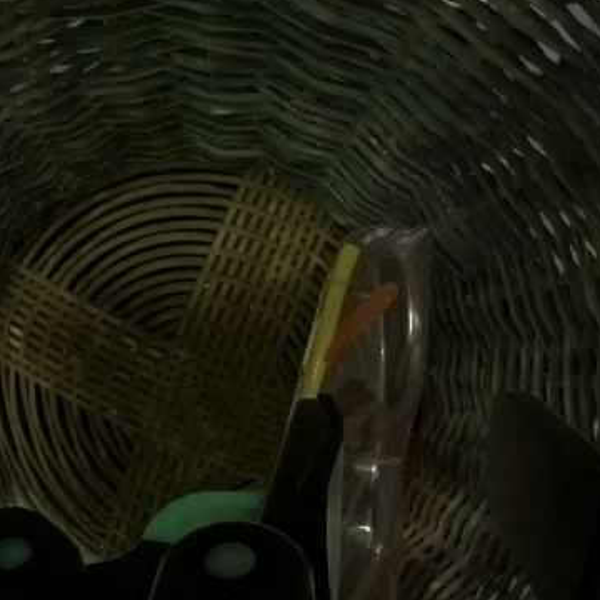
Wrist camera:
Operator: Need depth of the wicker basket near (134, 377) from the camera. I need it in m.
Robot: Roughly 0.155 m from the viewpoint.
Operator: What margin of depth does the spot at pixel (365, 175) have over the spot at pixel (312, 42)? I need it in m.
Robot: 0.044 m farther.
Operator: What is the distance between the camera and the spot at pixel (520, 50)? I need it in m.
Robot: Maybe 0.063 m.
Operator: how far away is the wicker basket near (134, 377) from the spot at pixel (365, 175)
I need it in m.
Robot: Roughly 0.107 m in a straight line.
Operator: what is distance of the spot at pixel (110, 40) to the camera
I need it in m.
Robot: It's roughly 0.090 m from the lens.
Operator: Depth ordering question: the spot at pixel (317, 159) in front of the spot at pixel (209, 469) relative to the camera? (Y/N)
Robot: Y
